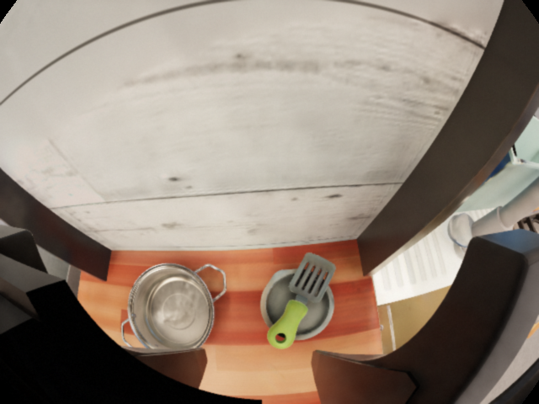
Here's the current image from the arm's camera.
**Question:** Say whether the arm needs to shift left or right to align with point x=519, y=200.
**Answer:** right

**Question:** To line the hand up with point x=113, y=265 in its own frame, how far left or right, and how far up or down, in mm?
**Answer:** 200 millimeters to the left, then 17 millimeters down

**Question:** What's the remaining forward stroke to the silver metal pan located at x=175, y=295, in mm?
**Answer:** 112 millimeters

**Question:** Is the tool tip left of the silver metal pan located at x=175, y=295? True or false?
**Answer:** false

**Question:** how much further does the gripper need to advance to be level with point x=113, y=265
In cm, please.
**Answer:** 13.1 centimeters

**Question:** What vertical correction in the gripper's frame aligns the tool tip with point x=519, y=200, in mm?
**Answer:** 83 millimeters up

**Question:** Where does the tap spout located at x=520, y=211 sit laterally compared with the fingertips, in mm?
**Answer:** 277 millimeters to the right

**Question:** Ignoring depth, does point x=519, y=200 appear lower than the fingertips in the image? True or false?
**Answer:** false

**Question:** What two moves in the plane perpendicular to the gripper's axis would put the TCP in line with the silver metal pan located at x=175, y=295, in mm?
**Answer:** 99 millimeters to the left, then 36 millimeters down

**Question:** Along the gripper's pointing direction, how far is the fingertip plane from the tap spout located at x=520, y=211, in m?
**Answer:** 0.036 meters

